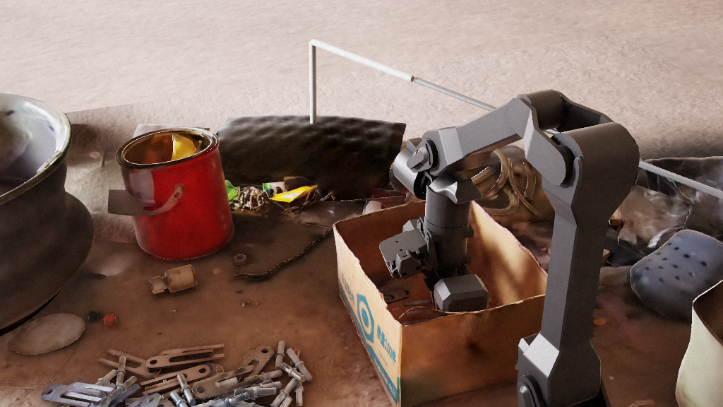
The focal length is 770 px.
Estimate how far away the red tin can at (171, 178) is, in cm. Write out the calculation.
True span ≈ 21.4 cm
Edges: (163, 129), (185, 259)
Span in the image = √((185 − 163)² + (259 − 129)²) = 132 px
Distance = focal length × true span ÷ span in the image = 770 × 21.4 ÷ 132 = 124.8 cm
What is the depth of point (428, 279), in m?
1.020
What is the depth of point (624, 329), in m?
1.101
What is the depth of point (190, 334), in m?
1.072
